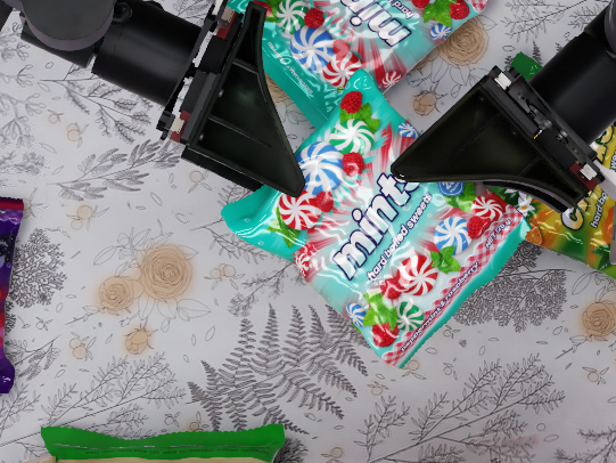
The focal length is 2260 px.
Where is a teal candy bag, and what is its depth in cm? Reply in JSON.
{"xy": [397, 301], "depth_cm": 144.8}
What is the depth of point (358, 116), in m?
1.456
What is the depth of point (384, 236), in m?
1.446
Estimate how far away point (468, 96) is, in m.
1.431
